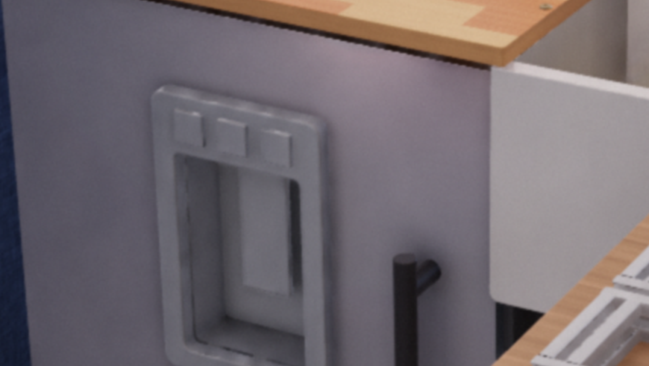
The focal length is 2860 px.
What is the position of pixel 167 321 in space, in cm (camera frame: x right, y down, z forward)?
(-9.6, 8.4, 175.1)

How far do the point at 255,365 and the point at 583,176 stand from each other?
27.5 cm

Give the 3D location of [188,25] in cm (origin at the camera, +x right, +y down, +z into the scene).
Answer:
(-7.9, -9.2, 166.7)

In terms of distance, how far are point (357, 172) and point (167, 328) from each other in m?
0.18

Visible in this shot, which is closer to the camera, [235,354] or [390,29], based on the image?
[390,29]

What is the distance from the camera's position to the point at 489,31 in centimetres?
157.5

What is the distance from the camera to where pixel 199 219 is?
1.74 meters

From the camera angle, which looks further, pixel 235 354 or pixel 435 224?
pixel 235 354

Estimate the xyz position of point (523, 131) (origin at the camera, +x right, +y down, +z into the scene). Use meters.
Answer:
(0.110, -0.028, 1.570)

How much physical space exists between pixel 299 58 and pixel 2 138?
0.34 metres

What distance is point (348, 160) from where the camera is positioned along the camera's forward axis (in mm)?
1645

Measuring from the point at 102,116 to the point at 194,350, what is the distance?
15.4 cm

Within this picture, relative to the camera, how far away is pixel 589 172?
1558 mm

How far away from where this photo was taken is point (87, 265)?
5.851ft

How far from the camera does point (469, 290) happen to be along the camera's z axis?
163.7cm

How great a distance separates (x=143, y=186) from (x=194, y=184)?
0.03 m

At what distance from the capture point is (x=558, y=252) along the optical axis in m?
1.59

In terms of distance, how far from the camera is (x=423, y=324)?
5.458 feet

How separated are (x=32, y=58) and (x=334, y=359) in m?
0.26

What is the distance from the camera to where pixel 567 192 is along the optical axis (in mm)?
1570
